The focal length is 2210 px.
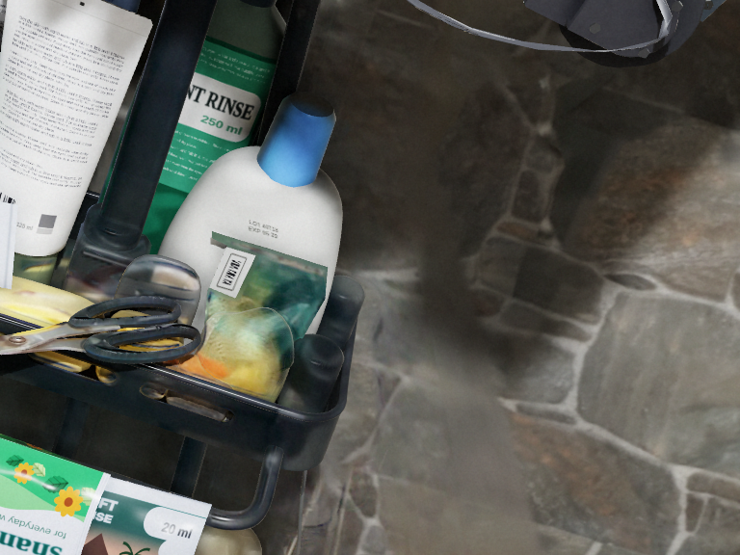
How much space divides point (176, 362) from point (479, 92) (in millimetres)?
227

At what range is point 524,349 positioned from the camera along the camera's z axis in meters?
1.319

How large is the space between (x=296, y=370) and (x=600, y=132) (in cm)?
21.7

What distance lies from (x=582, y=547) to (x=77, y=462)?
38.2 cm

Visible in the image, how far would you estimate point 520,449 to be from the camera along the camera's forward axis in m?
1.359

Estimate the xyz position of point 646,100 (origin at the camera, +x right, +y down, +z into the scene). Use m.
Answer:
(0.153, -0.098, 1.225)

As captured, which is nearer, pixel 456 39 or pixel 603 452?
pixel 456 39

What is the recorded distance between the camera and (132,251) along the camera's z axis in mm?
1217

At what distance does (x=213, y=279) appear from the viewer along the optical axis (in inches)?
47.14

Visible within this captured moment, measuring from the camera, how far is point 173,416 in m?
1.179

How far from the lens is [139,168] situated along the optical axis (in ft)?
3.921

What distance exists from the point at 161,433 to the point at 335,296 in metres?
0.201

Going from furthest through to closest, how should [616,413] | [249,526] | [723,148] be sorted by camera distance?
[616,413]
[723,148]
[249,526]

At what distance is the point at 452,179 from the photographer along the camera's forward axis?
1258mm

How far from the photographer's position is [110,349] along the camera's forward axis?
45.11 inches

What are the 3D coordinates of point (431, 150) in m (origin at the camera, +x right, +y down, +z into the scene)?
(0.035, -0.072, 1.249)

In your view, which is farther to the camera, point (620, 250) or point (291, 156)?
point (620, 250)
